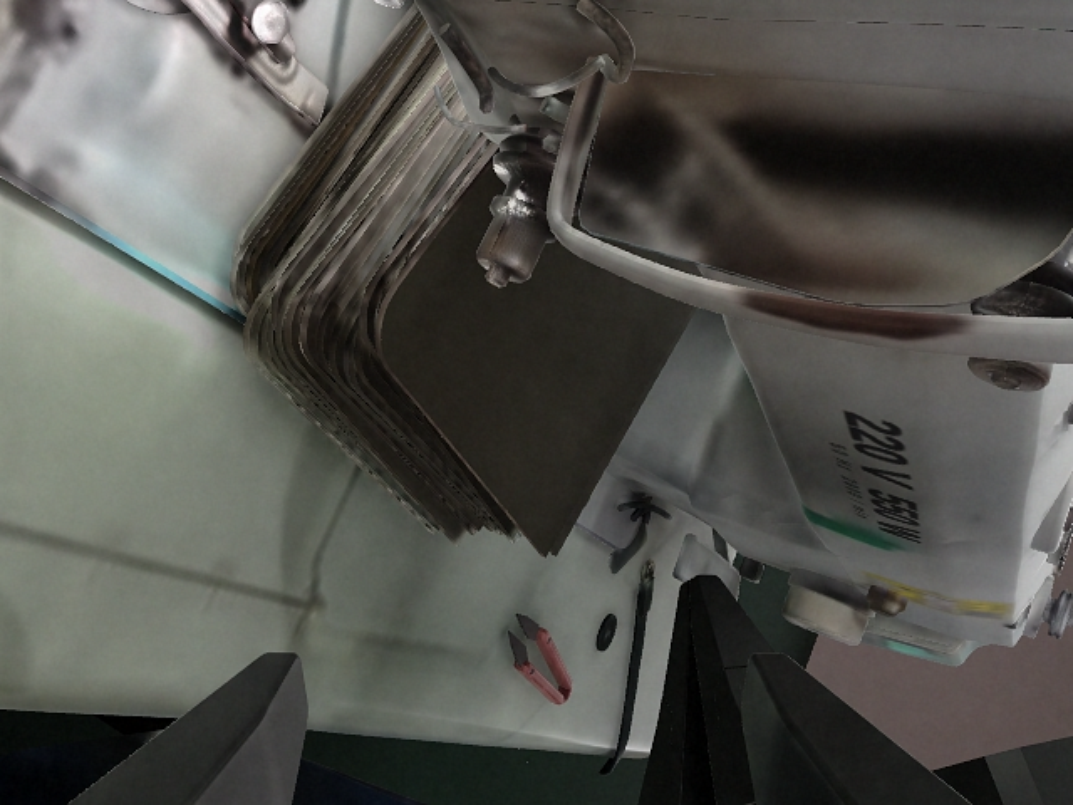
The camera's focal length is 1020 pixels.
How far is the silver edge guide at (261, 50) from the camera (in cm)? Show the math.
Actual span ≈ 1.8 cm
Endpoints: (244, 68), (290, 22)
Span in the image = √((290 − 244)² + (68 − 22)²) = 65 px
Depth = focal length × actual span ÷ span in the image = 1020 × 1.8 ÷ 65 = 28.2 cm
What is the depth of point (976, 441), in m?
0.266
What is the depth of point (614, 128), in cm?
17.0
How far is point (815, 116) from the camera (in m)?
0.156
